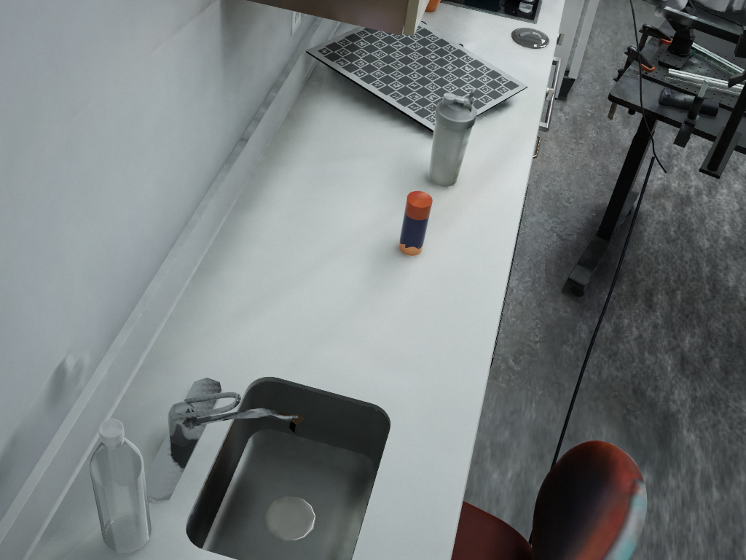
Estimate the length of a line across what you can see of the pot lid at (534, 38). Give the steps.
Real span ≈ 11.0 cm
Endpoints: (512, 38), (548, 38)
Apparent span = 548 − 512 = 36 px
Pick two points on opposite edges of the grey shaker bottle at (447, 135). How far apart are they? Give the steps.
Real span ≈ 7.9 cm
Endpoints: (433, 134), (469, 138)
Apparent span = √((469 − 433)² + (138 − 134)²) = 36 px
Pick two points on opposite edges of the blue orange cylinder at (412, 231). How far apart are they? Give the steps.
Real span ≈ 14.3 cm
Endpoints: (408, 255), (421, 191)
Apparent span = √((421 − 408)² + (255 − 191)²) = 65 px
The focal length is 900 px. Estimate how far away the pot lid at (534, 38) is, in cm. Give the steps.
Distance = focal length × real span / apparent span = 900 × 11.0 / 36 = 275.0 cm
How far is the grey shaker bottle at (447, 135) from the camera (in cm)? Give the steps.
Distance = focal length × real span / apparent span = 900 × 7.9 / 36 = 197.5 cm
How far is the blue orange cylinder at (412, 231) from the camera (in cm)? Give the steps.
Distance = focal length × real span / apparent span = 900 × 14.3 / 65 = 198.0 cm
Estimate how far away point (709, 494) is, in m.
2.611
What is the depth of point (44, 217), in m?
1.158
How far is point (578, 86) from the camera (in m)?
4.140
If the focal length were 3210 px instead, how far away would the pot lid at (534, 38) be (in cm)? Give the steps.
Distance = focal length × real span / apparent span = 3210 × 11.0 / 36 = 980.8 cm
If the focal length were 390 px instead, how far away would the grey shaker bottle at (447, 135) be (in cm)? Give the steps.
Distance = focal length × real span / apparent span = 390 × 7.9 / 36 = 85.6 cm
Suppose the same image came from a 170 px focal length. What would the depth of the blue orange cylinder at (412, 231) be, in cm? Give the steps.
Distance = focal length × real span / apparent span = 170 × 14.3 / 65 = 37.4 cm
